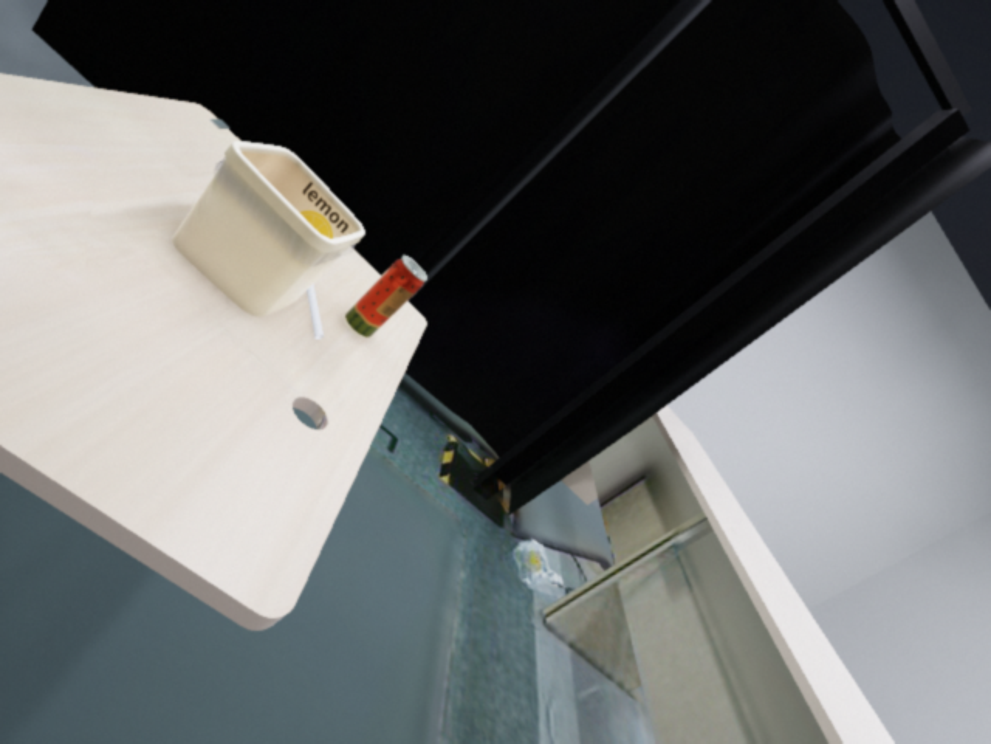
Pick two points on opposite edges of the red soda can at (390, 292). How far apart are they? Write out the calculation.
Real span ~ 15.2 cm
Edges: (351, 331), (418, 265)
Span in pixels = sqrt((418 - 351)**2 + (331 - 265)**2) = 94 px
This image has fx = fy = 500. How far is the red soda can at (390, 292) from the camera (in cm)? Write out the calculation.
Depth = focal length * real span / span in pixels = 500 * 15.2 / 94 = 80.9 cm
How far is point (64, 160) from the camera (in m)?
0.570
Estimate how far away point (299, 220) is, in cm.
58.6
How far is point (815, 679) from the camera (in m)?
1.147
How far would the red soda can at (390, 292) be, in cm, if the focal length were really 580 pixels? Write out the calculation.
Depth = focal length * real span / span in pixels = 580 * 15.2 / 94 = 93.8 cm
